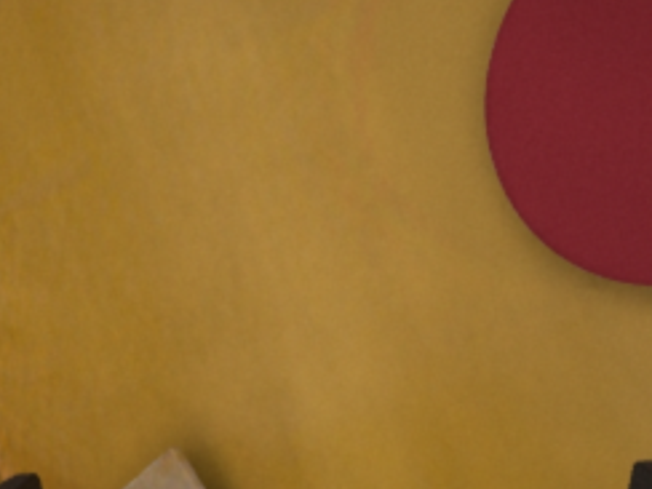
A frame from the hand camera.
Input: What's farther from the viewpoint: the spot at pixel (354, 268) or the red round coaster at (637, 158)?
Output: spot at pixel (354, 268)
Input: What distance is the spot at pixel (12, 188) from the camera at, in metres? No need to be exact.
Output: 0.41
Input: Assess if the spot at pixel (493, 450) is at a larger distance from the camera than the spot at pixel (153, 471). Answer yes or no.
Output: no
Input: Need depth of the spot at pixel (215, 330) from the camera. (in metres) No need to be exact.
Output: 0.31
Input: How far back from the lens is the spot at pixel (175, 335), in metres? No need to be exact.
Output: 0.33
